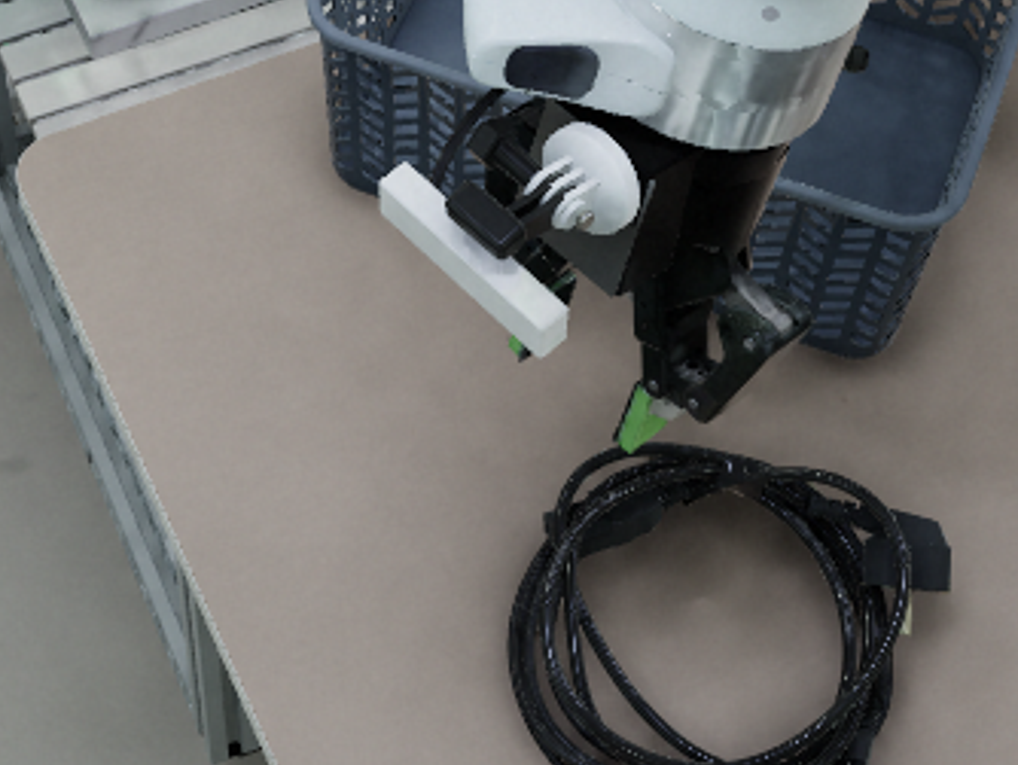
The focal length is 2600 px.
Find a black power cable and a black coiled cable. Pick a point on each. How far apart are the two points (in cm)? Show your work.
Black power cable: pixel (903, 562), depth ≈ 108.9 cm
Black coiled cable: pixel (525, 678), depth ≈ 112.1 cm
Difference across the image ≈ 16.5 cm
Depth difference = 112.1 − 108.9 = 3.2 cm
Straight-line distance = √(difference across the image² + depth difference²) = √(16.5² + 3.2²) = 16.8 cm
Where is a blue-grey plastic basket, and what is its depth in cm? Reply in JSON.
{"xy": [900, 178], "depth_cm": 127.6}
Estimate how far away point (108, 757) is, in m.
2.06
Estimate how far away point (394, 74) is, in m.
1.18
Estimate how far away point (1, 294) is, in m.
2.32
